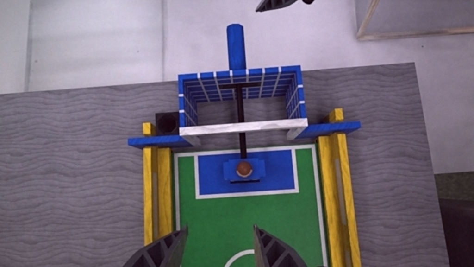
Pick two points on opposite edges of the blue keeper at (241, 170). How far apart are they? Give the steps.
Actual size: about 3.2 cm
Opposite edges: (223, 172), (265, 169)
Size in pixels = sqrt((265 - 223)^2 + (172 - 169)^2) = 42 px
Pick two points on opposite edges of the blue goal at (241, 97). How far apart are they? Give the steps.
Actual size: about 4.7 cm
Opposite edges: (239, 69), (244, 132)
Size in pixels = sqrt((244 - 239)^2 + (132 - 69)^2) = 63 px
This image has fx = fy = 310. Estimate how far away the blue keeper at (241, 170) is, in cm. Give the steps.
Distance from the camera = focal length * actual size / size in pixels = 310 * 3.2 / 42 = 23.6 cm
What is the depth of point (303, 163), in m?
0.276
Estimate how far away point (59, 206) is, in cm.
28.6
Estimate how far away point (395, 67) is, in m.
0.298
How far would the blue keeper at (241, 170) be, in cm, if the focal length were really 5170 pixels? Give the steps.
Distance from the camera = focal length * actual size / size in pixels = 5170 * 3.2 / 42 = 393.9 cm
